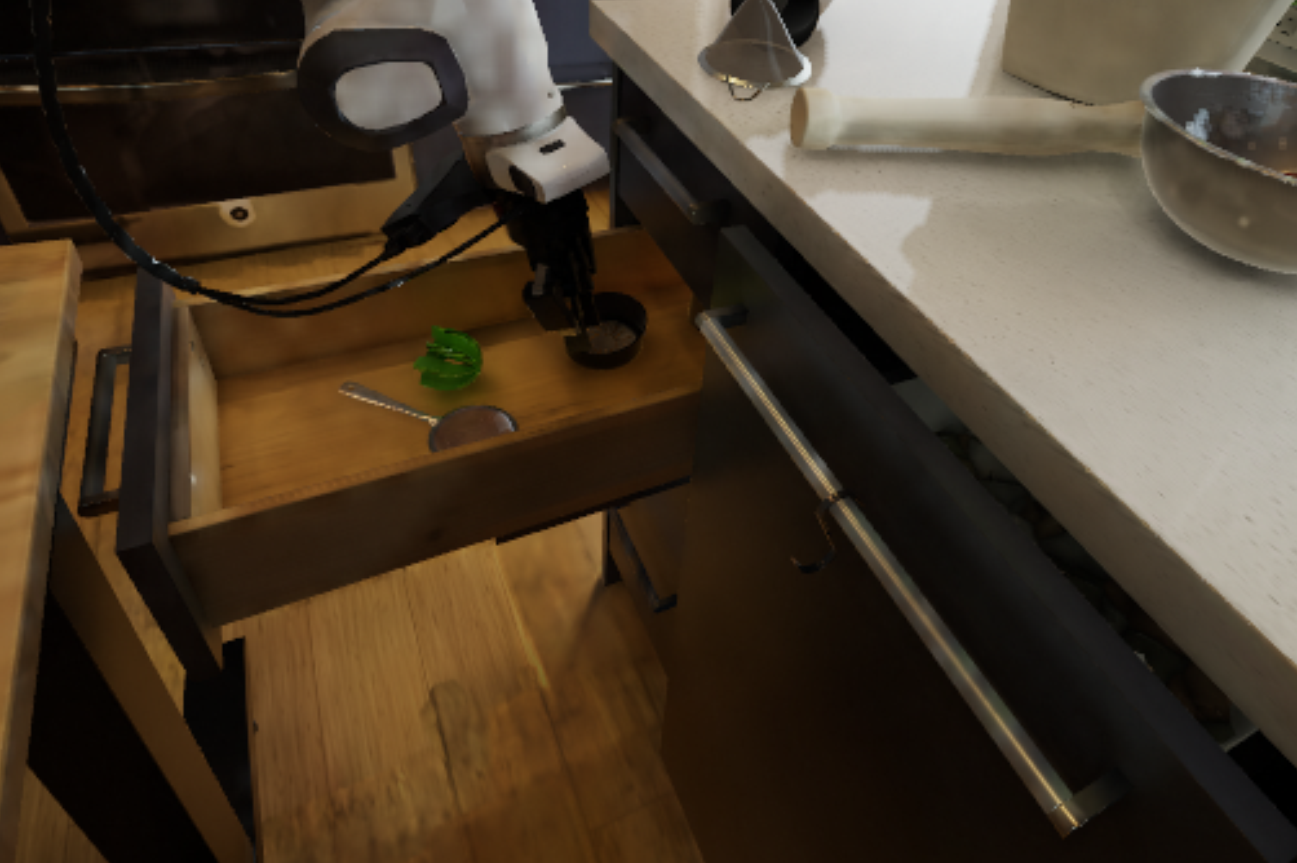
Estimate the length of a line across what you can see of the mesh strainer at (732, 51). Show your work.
Physical size ≈ 7.7 cm
Edge pixels: (698, 62), (787, 34)
Size in the image = √((787 − 698)² + (62 − 34)²) = 93 px
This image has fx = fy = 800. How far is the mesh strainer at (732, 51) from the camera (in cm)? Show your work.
Distance = focal length × physical size / size in the image = 800 × 7.7 / 93 = 66.2 cm
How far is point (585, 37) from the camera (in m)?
1.950
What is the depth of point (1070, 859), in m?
0.351
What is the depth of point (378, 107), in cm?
55.9
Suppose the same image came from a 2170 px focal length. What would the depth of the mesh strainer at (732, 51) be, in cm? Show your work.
Distance = focal length × physical size / size in the image = 2170 × 7.7 / 93 = 179.7 cm
